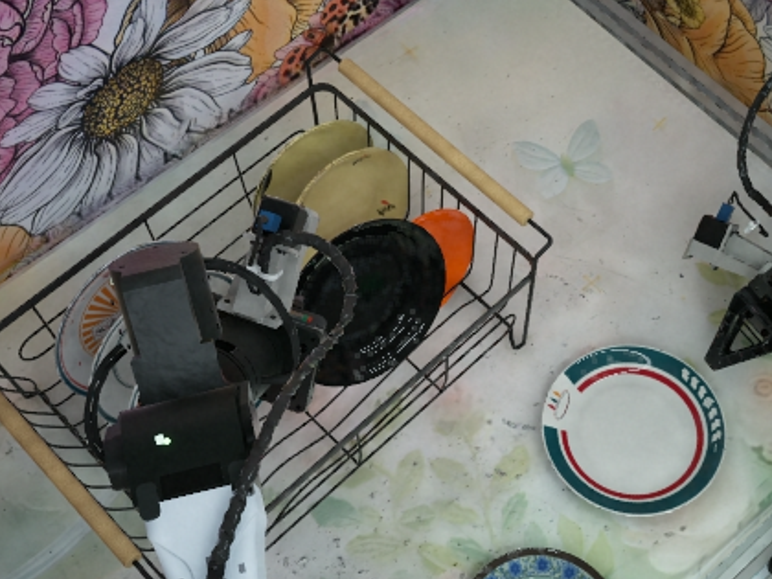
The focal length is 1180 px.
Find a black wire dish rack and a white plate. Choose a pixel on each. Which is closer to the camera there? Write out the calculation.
Black wire dish rack: at (10, 418), depth ≈ 98.8 cm
White plate: at (613, 442), depth ≈ 116.2 cm
Comparison: 98.8 < 116.2
Closer: black wire dish rack
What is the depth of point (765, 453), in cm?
116.0
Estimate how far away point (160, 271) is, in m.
0.690
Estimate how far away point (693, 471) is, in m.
1.143
